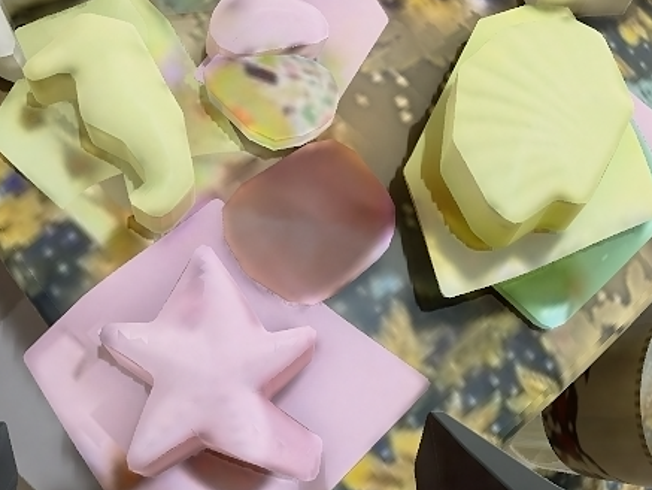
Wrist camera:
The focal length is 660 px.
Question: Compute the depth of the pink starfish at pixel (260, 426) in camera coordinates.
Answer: Approximately 15.4 cm.

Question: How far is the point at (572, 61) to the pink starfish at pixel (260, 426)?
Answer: Approximately 12.4 cm.

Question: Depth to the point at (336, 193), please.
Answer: Approximately 18.6 cm.

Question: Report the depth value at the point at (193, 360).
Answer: Approximately 14.9 cm.

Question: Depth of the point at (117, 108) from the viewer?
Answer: Approximately 16.5 cm.

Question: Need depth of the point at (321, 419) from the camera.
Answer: Approximately 17.6 cm.

